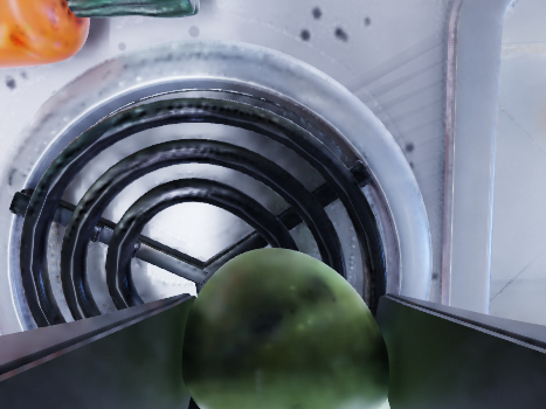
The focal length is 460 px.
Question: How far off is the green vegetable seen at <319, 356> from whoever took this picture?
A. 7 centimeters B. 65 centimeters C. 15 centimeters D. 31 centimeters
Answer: A. 7 centimeters

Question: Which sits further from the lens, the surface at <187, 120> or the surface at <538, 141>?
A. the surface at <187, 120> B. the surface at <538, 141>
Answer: B. the surface at <538, 141>

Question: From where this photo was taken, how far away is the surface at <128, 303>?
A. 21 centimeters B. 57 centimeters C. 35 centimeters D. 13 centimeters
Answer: D. 13 centimeters

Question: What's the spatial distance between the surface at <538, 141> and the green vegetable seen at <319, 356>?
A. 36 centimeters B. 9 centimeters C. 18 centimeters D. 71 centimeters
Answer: C. 18 centimeters

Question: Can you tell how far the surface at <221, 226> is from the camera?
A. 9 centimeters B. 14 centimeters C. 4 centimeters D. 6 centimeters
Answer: B. 14 centimeters

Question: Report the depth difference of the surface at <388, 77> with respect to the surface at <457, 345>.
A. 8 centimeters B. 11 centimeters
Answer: A. 8 centimeters

